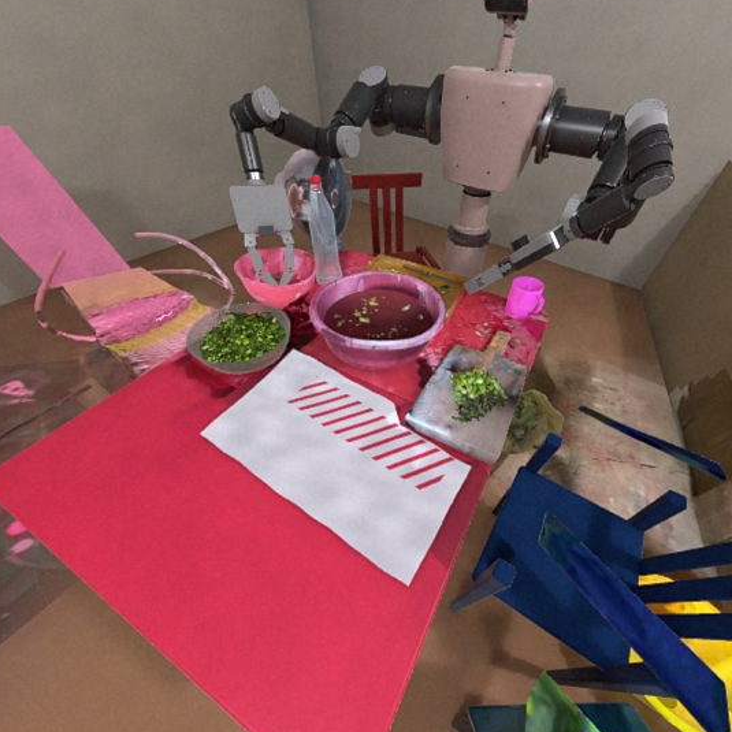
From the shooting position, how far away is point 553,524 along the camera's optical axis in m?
0.643

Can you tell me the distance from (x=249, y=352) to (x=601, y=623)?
43.24 inches

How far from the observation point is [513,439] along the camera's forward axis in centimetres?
130.7

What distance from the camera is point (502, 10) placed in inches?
32.08

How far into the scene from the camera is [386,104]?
1.101 meters

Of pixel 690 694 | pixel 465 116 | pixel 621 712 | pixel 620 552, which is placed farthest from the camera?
pixel 465 116

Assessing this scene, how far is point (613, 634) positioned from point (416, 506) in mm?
638

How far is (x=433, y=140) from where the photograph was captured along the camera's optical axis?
1.076m

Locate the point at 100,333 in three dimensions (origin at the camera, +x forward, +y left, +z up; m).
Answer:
(1.549, 1.124, 0.111)

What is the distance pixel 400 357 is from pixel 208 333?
50.2 cm

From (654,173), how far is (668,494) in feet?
2.455

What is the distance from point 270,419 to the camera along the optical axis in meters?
0.723

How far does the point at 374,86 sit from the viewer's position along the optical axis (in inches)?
42.15

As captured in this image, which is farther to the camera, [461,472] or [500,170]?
[500,170]

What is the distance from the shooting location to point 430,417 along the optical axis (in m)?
0.664

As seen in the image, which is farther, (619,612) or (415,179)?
(415,179)

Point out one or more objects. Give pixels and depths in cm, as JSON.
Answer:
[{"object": "blue chair", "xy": [595, 565], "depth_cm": 57.4}, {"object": "grey wooden cutting board", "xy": [491, 430], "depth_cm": 62.5}, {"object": "red chair", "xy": [393, 178], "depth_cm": 187.8}, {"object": "white sheet", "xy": [368, 468], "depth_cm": 62.0}]

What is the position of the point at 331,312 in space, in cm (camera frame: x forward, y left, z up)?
(92.0, 8.2, 13.3)
